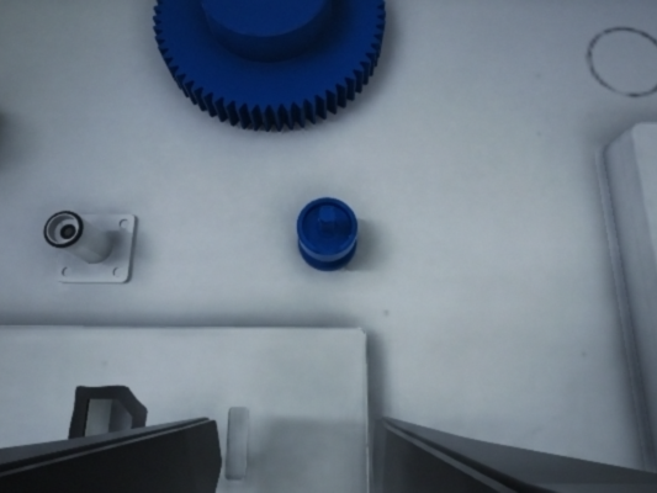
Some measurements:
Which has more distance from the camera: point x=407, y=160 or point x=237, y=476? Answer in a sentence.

It would be point x=407, y=160.

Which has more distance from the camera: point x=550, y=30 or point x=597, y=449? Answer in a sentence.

It would be point x=550, y=30.

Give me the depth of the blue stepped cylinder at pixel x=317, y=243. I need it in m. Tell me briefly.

Looks like 0.104 m.

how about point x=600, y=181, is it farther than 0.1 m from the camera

Yes.

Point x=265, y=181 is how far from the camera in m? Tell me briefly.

Approximately 0.122 m.

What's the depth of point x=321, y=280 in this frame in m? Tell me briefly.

About 0.115 m from the camera.

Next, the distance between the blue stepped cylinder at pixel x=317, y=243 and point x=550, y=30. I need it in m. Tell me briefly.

Looks like 0.096 m.

